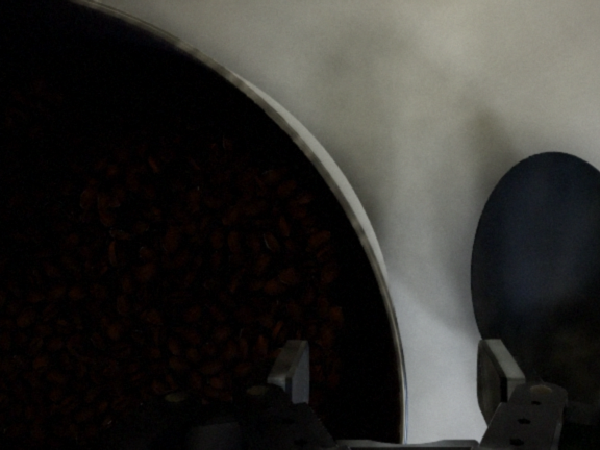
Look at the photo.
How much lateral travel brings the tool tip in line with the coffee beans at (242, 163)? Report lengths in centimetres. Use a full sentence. Taken left-right from the claw, the coffee beans at (242, 163) are located 6.3 cm to the left.
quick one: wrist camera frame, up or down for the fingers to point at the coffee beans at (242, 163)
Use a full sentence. Aiming the end effector at the coffee beans at (242, 163) requires, in the camera image, a move up.
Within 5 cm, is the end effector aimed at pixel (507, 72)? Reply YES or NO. NO
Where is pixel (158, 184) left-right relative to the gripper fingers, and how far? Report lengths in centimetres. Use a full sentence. The left/right displacement of pixel (158, 184) relative to the tool tip is 10.1 cm to the left.
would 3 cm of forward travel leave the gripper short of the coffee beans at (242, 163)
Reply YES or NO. YES
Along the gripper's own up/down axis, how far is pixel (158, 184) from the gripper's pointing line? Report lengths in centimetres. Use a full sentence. In the gripper's own frame, pixel (158, 184)'s up/down displacement from the approach line is 5.3 cm up.
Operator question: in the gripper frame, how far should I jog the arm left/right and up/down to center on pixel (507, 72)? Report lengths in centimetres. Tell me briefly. You'd move 5.2 cm to the right and 10.2 cm up.
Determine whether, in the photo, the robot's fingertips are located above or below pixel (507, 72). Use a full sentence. In the photo, the robot's fingertips are below pixel (507, 72).
